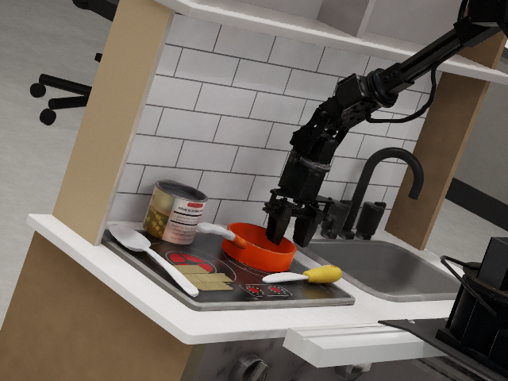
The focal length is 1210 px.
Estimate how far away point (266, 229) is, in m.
1.482
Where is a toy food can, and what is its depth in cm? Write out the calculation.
Pixel: (178, 225)
Opposite edges: (149, 204), (199, 220)
Span in the image = √((199 - 149)² + (220 - 204)²) = 52 px
True span ≈ 6.2 cm
Depth = focal length · true span / span in the image = 1210 · 6.2 / 52 = 144.3 cm
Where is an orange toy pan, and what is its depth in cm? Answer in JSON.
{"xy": [243, 245], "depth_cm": 142.4}
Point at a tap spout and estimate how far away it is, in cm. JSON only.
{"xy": [348, 226], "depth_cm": 171.2}
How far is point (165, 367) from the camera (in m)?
1.218
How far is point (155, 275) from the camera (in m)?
1.286
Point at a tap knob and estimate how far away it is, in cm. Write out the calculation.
Pixel: (373, 218)
Opposite edges: (365, 234), (375, 201)
Span in the image = √((375 - 365)² + (234 - 201)²) = 34 px
True span ≈ 4.9 cm
Depth = focal length · true span / span in the image = 1210 · 4.9 / 34 = 174.4 cm
